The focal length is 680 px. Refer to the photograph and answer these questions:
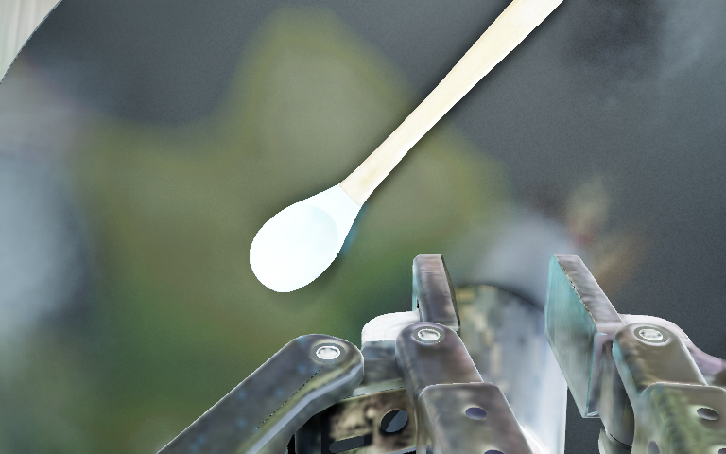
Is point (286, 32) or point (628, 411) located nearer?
point (628, 411)

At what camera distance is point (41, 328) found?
2.276ft

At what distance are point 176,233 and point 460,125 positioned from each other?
27.0 cm

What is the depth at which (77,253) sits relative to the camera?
0.643 metres

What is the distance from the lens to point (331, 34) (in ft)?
1.614

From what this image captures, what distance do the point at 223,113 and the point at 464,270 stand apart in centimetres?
22.6

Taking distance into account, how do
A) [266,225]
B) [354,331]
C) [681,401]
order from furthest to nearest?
[354,331]
[266,225]
[681,401]

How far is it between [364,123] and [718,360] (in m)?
0.400

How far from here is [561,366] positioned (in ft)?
0.510

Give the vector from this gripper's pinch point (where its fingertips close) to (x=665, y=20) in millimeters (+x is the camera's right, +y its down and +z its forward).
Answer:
(154, -144, 251)

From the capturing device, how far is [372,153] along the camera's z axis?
1.645ft

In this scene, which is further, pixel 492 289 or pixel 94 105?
pixel 94 105

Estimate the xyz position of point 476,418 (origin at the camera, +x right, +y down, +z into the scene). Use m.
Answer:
(0.016, 0.026, 0.093)

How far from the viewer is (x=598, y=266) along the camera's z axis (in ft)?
1.595

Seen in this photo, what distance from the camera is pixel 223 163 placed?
1.830 feet

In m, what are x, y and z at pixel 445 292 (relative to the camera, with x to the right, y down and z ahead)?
(0.018, 0.014, 0.144)

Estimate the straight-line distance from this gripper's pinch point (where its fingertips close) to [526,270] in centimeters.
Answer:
34.6

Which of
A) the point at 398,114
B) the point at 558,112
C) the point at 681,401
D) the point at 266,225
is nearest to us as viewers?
the point at 681,401

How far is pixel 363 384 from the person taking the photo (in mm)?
118

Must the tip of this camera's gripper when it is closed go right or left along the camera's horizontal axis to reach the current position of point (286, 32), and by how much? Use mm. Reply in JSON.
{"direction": "left", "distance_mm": 89}

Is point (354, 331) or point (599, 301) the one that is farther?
point (354, 331)

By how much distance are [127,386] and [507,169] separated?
0.439 m

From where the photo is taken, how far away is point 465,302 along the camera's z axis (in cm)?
49.0

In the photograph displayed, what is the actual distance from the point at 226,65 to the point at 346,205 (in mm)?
143

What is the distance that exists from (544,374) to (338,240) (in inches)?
7.23

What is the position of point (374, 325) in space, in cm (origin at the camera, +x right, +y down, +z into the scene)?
(0.2, 2.0, 13.7)

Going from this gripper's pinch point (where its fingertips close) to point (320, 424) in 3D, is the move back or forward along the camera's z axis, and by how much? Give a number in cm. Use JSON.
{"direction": "back", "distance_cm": 5.4}
